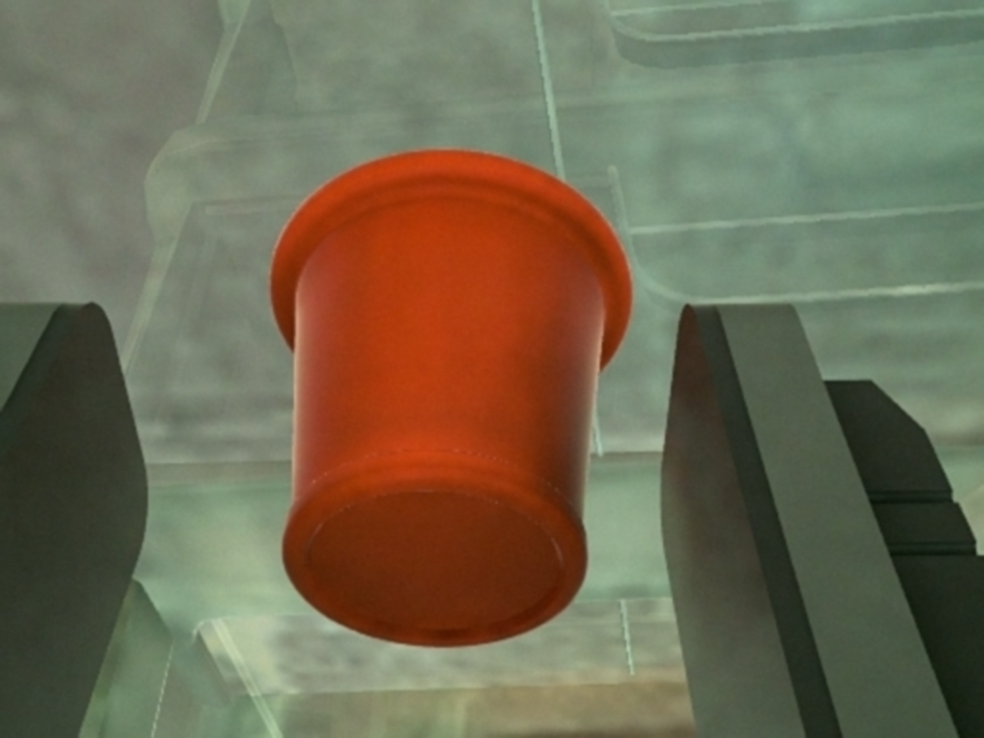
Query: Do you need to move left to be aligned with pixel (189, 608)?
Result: Yes
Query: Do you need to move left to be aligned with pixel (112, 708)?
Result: Yes
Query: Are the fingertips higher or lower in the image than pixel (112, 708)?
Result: Higher
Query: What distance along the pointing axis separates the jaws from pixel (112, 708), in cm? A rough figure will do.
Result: About 2 cm
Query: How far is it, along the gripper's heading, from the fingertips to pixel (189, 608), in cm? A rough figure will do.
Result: About 3 cm
